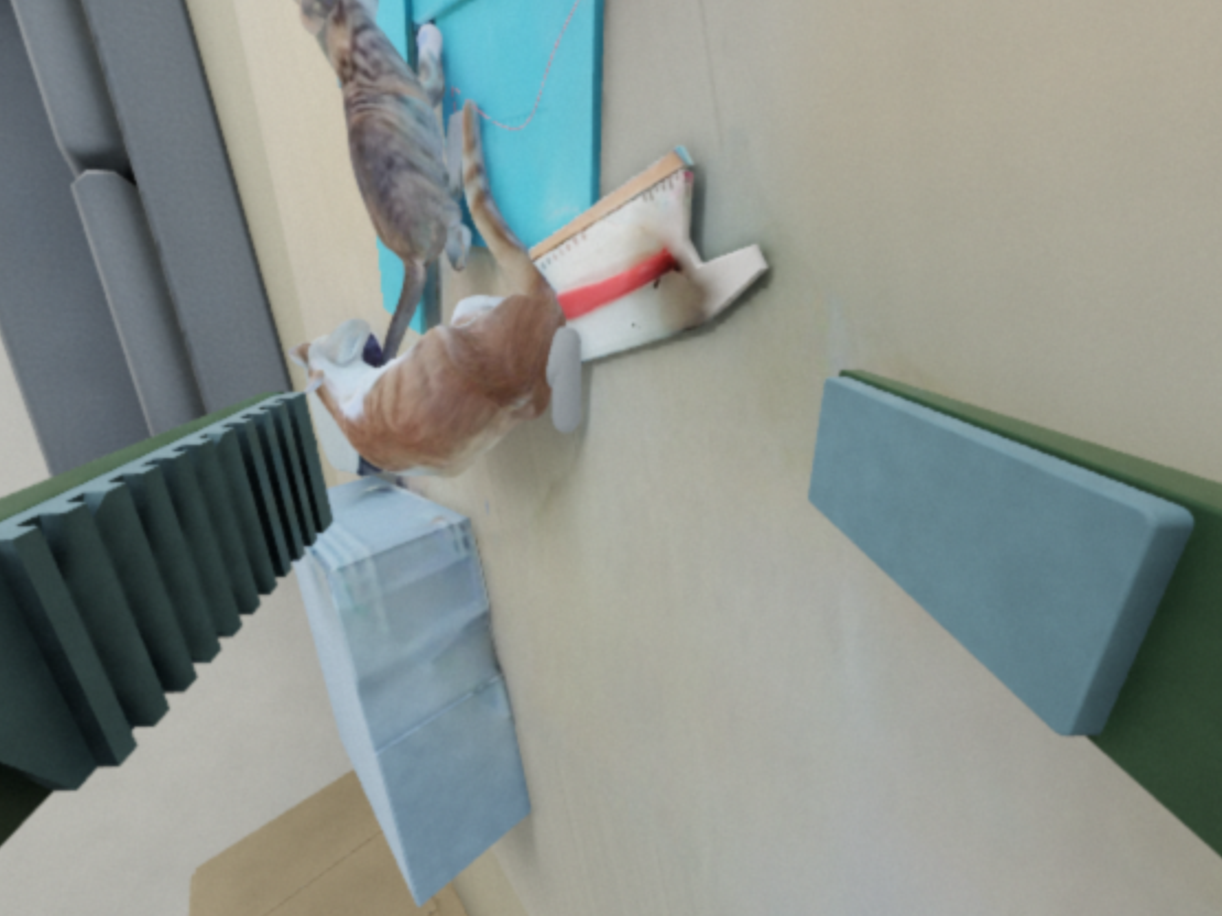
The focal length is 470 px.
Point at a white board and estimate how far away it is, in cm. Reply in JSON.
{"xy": [652, 274], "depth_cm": 31.9}
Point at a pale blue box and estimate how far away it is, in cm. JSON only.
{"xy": [415, 677], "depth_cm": 69.4}
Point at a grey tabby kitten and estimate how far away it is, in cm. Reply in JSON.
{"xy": [340, 18], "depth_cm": 39.3}
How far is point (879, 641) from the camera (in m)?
0.28
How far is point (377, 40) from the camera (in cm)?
40.1
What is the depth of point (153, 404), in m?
1.53
